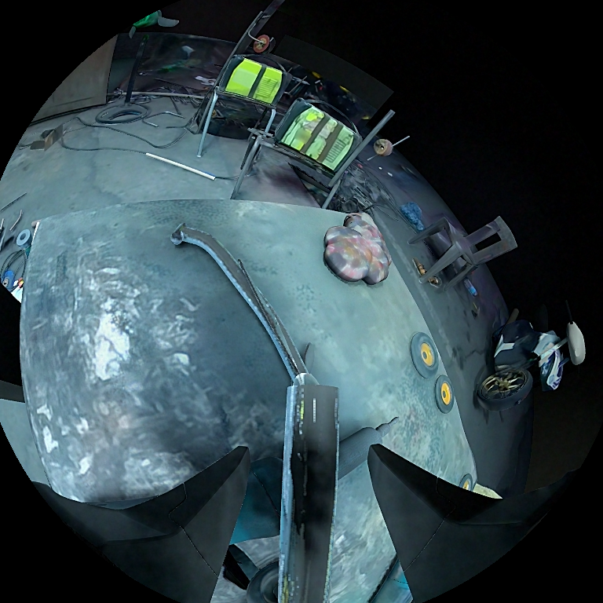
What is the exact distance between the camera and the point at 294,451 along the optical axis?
0.075m

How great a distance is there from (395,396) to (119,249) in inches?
17.20

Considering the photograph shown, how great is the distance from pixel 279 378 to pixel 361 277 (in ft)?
0.683

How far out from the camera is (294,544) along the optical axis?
0.169 ft

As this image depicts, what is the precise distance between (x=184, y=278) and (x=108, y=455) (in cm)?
20.9

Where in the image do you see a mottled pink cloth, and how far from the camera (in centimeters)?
(359,237), 37.1 centimeters

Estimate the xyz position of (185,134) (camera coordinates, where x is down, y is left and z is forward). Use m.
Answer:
(-0.954, 0.662, 0.908)

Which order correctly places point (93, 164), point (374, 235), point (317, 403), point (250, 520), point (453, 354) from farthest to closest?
1. point (453, 354)
2. point (93, 164)
3. point (374, 235)
4. point (250, 520)
5. point (317, 403)

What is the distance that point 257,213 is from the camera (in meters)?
0.338

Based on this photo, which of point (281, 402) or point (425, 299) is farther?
point (425, 299)

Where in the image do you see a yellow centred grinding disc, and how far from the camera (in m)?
[422,367], 0.360 m

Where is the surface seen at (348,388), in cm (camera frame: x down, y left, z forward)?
(11.5, -6.2, 27.8)

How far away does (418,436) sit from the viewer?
29.8 centimetres

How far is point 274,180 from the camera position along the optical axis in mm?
1027

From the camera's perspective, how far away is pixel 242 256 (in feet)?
0.936

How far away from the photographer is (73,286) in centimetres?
15.4

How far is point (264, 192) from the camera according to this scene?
3.111ft

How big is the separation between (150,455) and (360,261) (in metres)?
0.376

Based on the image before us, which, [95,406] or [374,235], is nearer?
[95,406]
